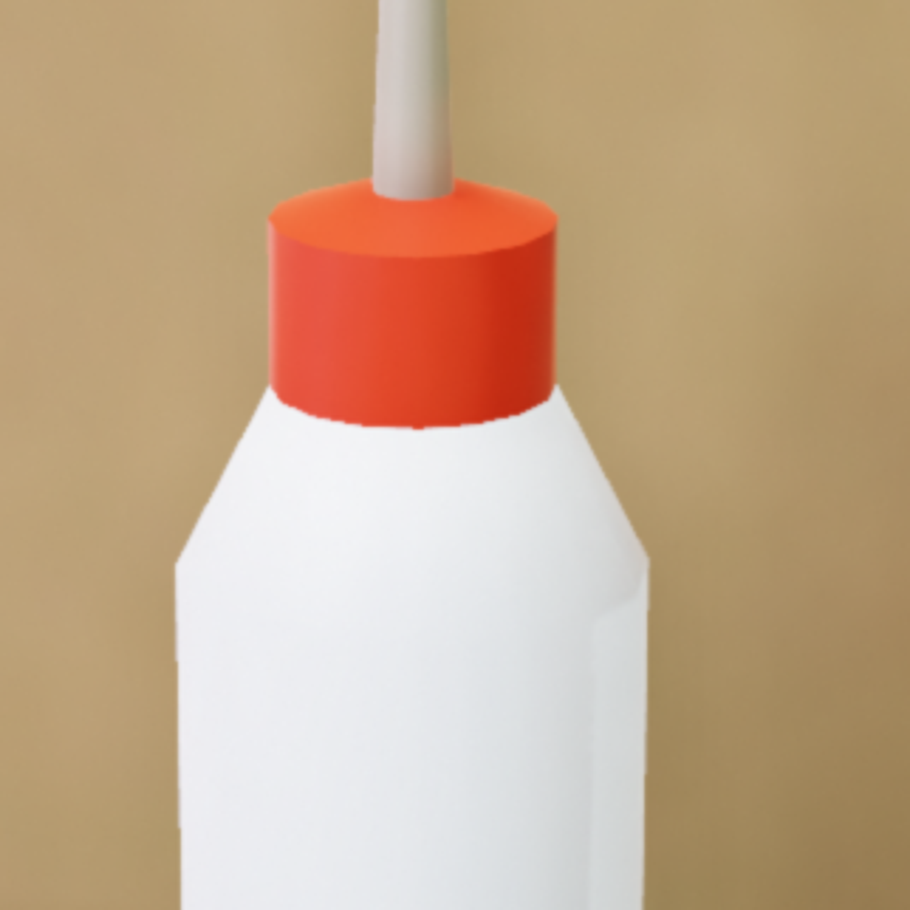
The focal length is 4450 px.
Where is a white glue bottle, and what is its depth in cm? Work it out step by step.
Location: (473, 857)
Edges: (178, 724), (643, 724)
Size in the image = 643 - 178 = 465 px
Actual size: about 3.9 cm
Distance from the camera = focal length * actual size / size in the image = 4450 * 3.9 / 465 = 37.3 cm
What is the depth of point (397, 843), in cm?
36.4
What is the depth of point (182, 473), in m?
0.439
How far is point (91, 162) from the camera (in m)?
0.432
